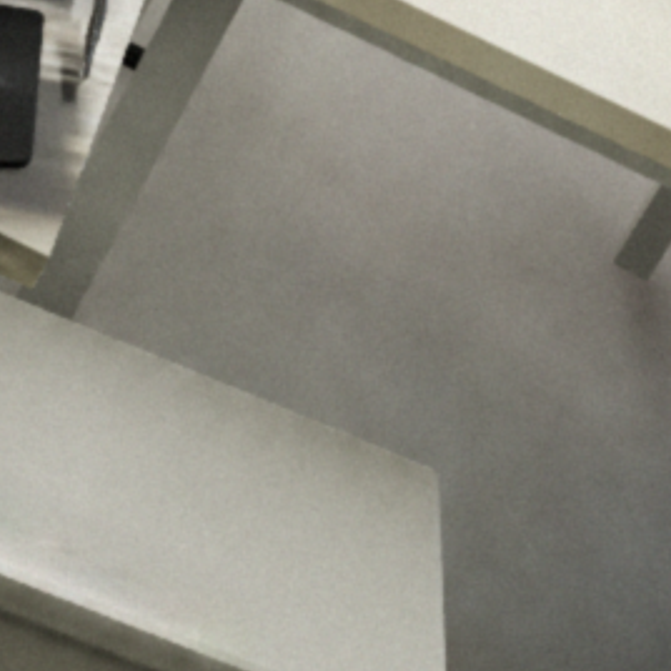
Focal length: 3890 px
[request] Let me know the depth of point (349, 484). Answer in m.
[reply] Approximately 2.52 metres.
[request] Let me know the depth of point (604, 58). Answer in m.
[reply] Approximately 2.47 metres.
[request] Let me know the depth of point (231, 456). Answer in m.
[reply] Approximately 2.48 metres.
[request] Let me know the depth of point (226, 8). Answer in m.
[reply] Approximately 2.47 metres.
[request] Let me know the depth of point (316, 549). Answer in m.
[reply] Approximately 2.44 metres.
